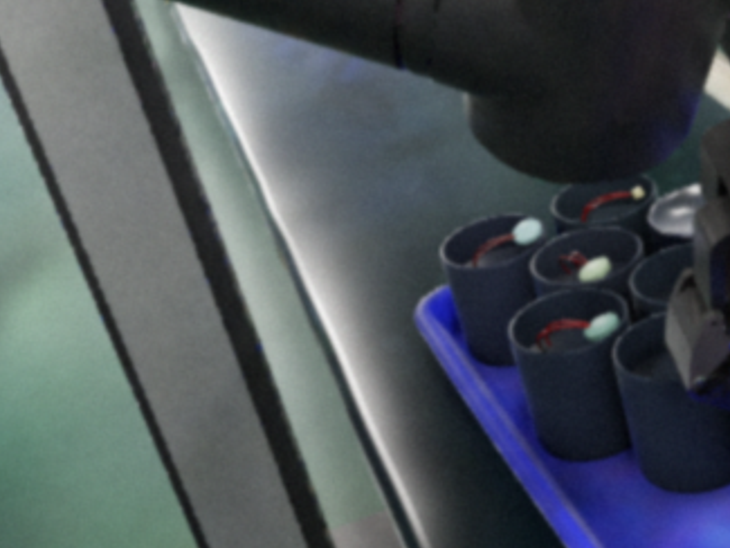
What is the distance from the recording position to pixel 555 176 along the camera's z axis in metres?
0.46

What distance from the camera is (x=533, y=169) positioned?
18.20 inches

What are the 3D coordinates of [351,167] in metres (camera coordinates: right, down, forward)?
(-0.010, -0.085, 1.195)

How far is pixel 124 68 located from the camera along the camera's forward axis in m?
0.98

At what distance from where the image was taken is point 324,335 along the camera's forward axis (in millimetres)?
969

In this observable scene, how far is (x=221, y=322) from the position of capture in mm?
1065

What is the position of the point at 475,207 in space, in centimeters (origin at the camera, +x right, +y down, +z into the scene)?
(7.9, -4.8, 107.0)

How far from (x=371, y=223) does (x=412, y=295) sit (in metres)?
0.13

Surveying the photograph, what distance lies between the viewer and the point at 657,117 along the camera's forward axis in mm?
442

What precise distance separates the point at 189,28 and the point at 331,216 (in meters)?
0.60

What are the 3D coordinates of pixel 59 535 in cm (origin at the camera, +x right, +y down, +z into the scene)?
(-45.0, 38.7, 225.4)

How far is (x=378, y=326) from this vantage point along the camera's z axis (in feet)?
3.15

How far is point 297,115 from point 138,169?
34.3 centimetres

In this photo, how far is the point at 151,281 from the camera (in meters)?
1.04

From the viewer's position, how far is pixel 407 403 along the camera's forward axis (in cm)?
87.1

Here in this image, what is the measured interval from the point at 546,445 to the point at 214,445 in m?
0.39
